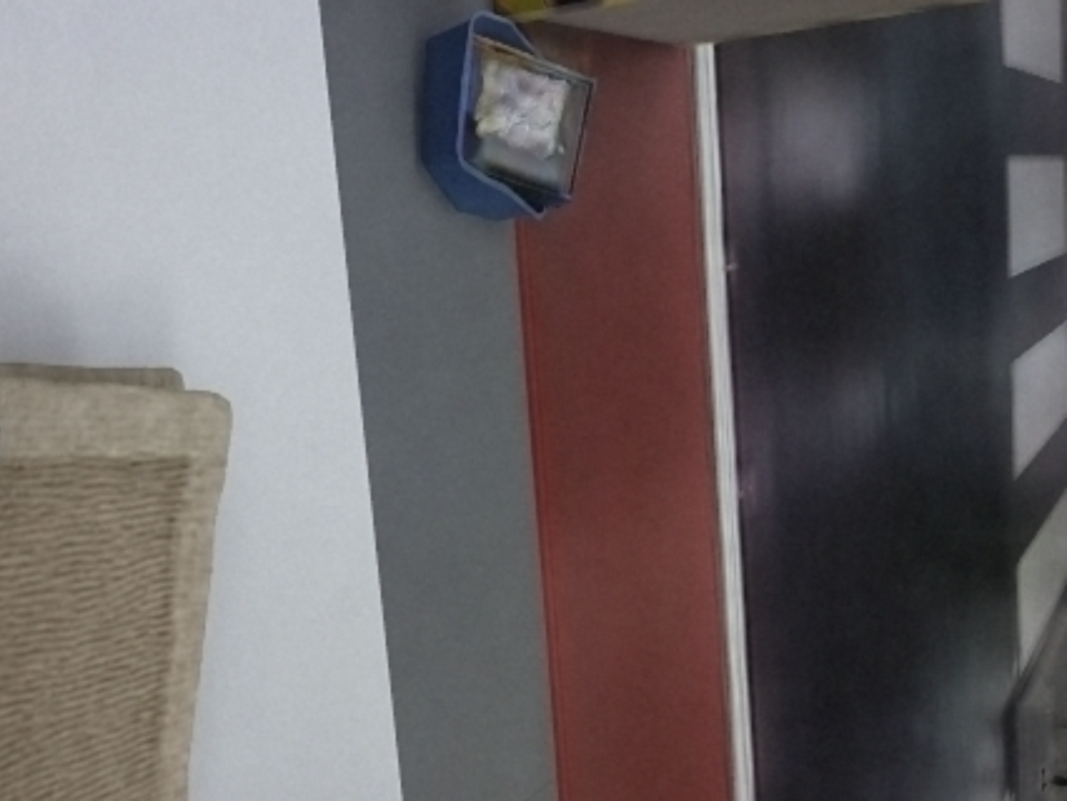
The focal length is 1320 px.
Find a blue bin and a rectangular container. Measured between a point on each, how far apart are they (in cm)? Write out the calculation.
Blue bin: pixel (442, 131), depth ≈ 182.6 cm
Rectangular container: pixel (534, 176), depth ≈ 194.4 cm
Difference across the image ≈ 14.5 cm
Depth difference = 194.4 − 182.6 = 11.8 cm
Distance = √(difference across the image² + depth difference²) = √(14.5² + 11.8²) = 18.7 cm
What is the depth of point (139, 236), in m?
0.306
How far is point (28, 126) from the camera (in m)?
0.279
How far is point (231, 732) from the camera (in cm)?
33.3
